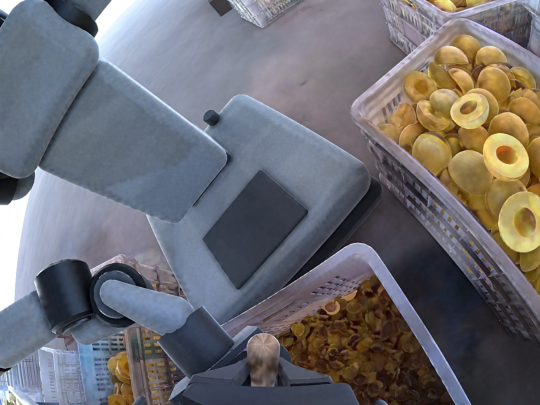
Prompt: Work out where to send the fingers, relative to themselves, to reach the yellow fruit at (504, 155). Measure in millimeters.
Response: 316 millimetres right, 183 millimetres up, 74 millimetres forward

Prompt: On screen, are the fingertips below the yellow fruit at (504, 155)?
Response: yes

